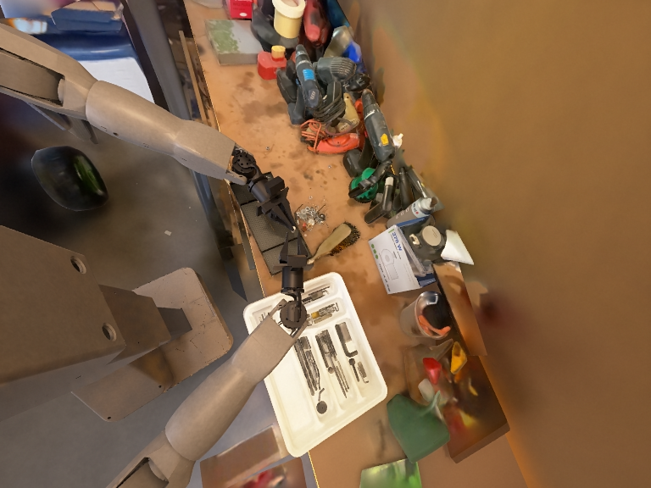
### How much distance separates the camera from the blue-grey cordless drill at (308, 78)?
78.6 cm

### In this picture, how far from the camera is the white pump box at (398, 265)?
76.5 cm

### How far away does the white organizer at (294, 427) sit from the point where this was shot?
65.9 cm

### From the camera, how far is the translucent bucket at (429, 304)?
77.6 cm

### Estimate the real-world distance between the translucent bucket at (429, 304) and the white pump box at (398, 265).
16.7 cm

